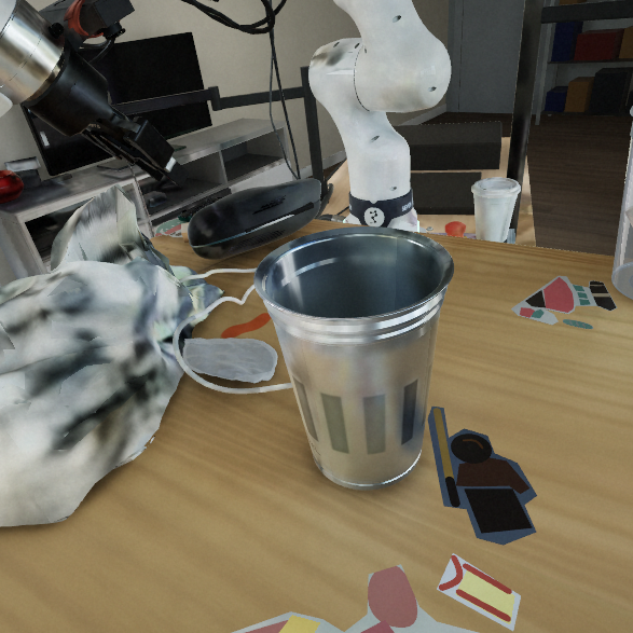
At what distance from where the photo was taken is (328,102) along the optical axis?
0.835 m

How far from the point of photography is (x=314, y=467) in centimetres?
28.3

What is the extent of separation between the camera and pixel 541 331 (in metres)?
0.368

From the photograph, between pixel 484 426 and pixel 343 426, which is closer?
pixel 343 426

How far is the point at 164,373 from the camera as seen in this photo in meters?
0.352

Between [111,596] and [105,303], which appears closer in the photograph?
[111,596]

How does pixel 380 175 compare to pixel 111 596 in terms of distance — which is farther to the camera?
pixel 380 175

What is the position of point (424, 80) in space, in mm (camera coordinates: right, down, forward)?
(158, -344, 713)

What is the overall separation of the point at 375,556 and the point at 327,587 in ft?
0.089

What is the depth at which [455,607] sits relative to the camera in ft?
0.684

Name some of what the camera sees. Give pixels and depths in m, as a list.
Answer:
- white lidded container (492,216): 0.954 m
- white charging cable (261,389): 0.323 m
- silver metal cup (348,381): 0.213 m
- small translucent bag (206,354): 0.370 m

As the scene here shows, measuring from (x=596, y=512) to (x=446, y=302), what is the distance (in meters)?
0.213

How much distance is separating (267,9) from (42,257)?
2.156 meters

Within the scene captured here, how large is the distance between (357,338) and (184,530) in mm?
149

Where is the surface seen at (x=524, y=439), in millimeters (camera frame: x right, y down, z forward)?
(123, 72, 282)

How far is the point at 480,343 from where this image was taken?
14.35 inches

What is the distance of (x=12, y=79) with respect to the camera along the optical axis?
0.451 metres

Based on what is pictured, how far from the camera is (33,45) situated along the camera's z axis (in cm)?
44.6
